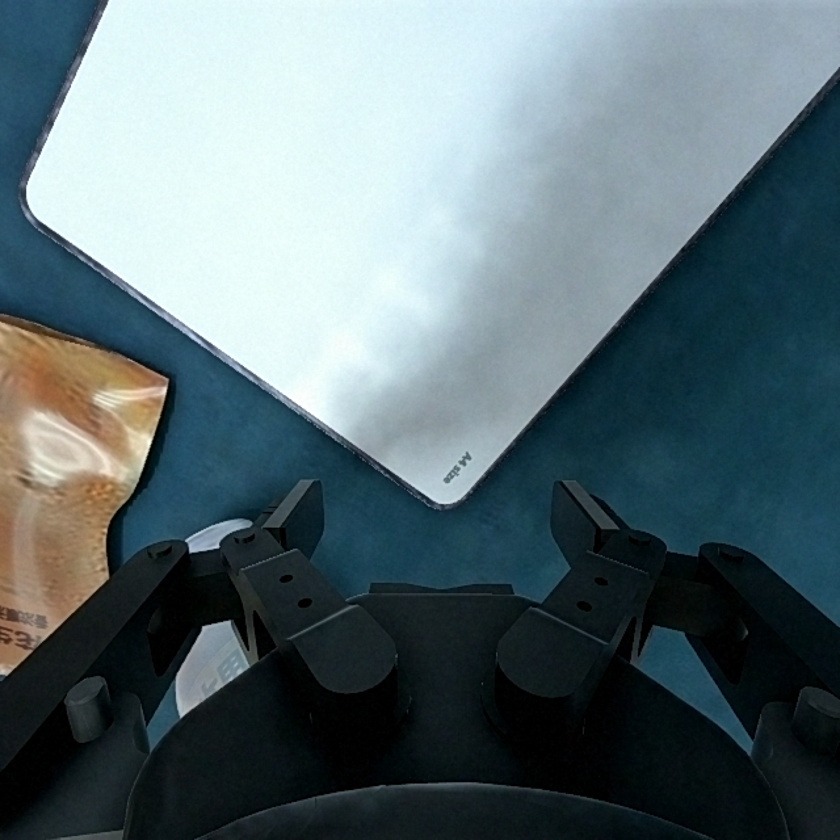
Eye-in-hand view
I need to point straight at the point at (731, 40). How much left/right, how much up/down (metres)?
0.103m right and 0.162m up

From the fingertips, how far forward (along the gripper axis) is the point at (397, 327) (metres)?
About 0.027m

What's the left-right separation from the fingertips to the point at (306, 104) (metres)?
0.049m left

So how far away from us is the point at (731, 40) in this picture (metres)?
About 0.138m

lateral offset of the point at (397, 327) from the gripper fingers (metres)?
0.017m left

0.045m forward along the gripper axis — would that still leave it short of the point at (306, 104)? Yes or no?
No

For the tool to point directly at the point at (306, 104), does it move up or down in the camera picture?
Up

